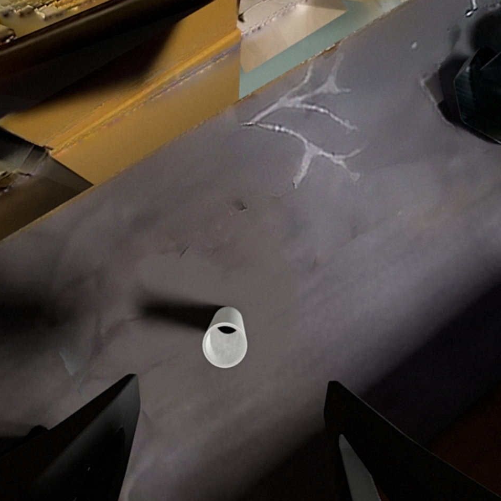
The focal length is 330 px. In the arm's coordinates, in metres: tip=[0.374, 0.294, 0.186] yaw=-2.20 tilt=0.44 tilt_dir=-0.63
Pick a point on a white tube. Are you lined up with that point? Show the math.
White tube: pixel (223, 356)
Spot straight below the gripper: (233, 314)
Error right in the image ≈ -0.005 m
Error up in the image ≈ -0.019 m
Image right, in the arm's axes = (cos(yaw), sin(yaw)) = (cos(-2.20), sin(-2.20)) = (-0.589, -0.808)
Image up, in the arm's axes = (-sin(yaw), cos(yaw)) = (0.808, -0.589)
Move = error right × image right + error up × image up = -0.005 × (-0.589, -0.808) + (-0.019) × (0.808, -0.589) = (-0.012, 0.015) m
Goal = tip + move = (0.374, 0.294) + (-0.012, 0.015) = (0.362, 0.309) m
Length of the move = √((-0.012)² + 0.015²) = 0.019 m
Lined up (within 0.02 m)? 0.019 < 0.02, so yes
